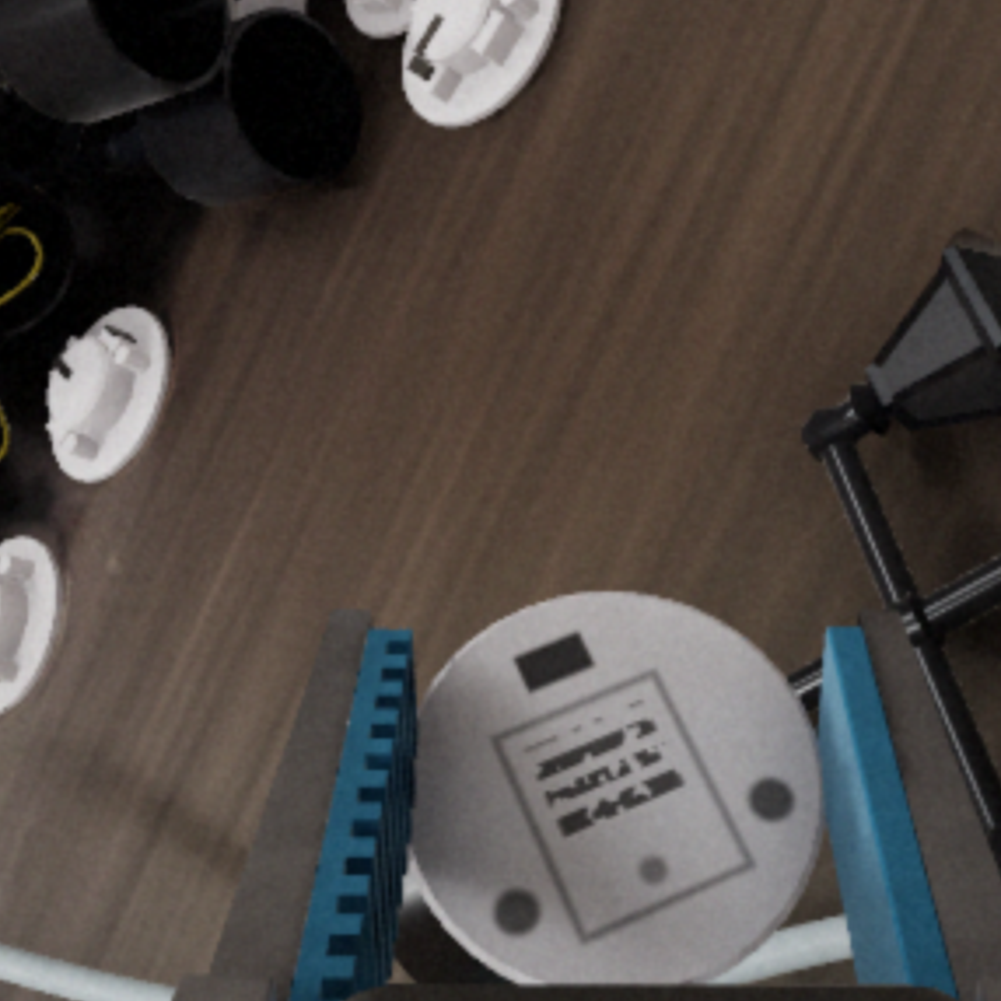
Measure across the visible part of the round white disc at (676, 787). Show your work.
Real size ≈ 3.7 cm
Opposite edges: (417, 787), (822, 787)
Size in the image = 822 − 417 = 405 px
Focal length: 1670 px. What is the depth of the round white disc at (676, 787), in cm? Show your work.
Distance = focal length × real size / size in the image = 1670 × 3.7 / 405 = 15.3 cm
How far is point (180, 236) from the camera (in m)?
0.36
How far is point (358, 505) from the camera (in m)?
0.30
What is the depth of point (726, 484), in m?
0.25
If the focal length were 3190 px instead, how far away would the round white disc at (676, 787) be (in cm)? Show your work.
Distance = focal length × real size / size in the image = 3190 × 3.7 / 405 = 29.1 cm
